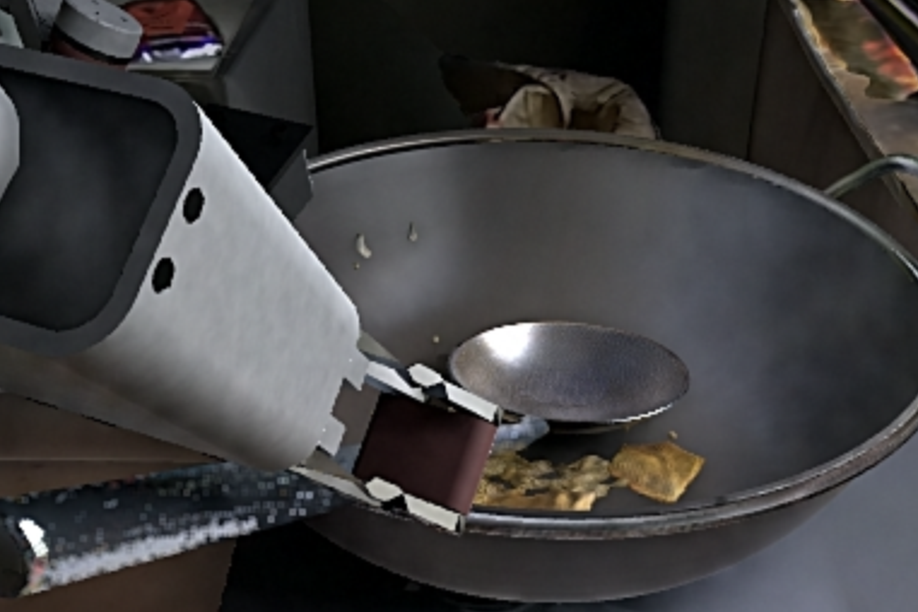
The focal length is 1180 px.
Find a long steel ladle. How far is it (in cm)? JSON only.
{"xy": [80, 516], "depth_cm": 22.4}
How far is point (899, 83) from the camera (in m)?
1.01
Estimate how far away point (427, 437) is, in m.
0.28
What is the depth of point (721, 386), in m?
0.64
